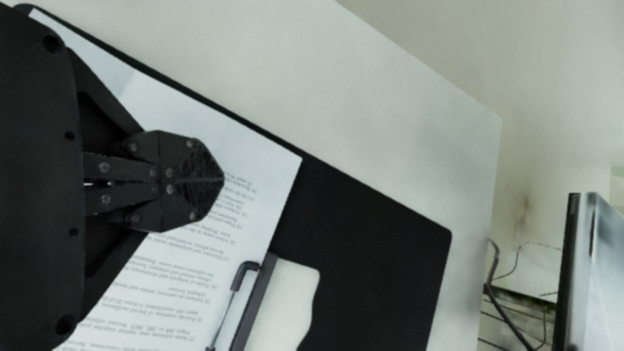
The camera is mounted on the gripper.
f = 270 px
Identify whichever of the spot at pixel (414, 290) and the spot at pixel (136, 301) lies farther from the camera. Answer: The spot at pixel (414, 290).
The spot at pixel (370, 314) is how far from the camera? Answer: About 31.1 cm.
camera to the spot at pixel (174, 292) distance pls Answer: About 20.3 cm.
Is the spot at pixel (433, 188) nearer to the camera than the spot at pixel (216, 257), or the other way round? Answer: The spot at pixel (216, 257).
What distance separates the spot at pixel (104, 258) from the camera? Answer: About 9.7 cm.
Work out how far the spot at pixel (104, 258) is from the spot at pixel (216, 257). Answer: About 12.9 cm.
